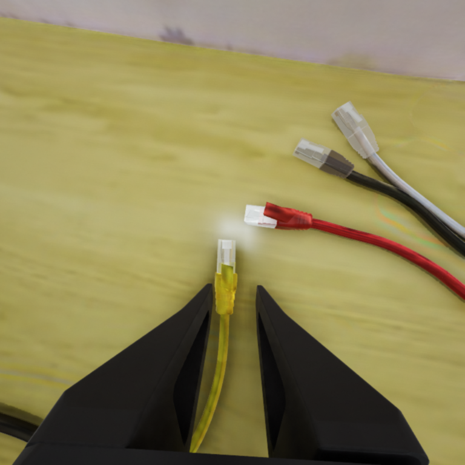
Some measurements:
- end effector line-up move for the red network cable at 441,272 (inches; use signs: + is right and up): 5.2, 0.3
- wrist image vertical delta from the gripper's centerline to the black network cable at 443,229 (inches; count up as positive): 1.2
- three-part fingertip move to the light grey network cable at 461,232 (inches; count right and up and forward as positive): 5.9, 1.1, 1.3
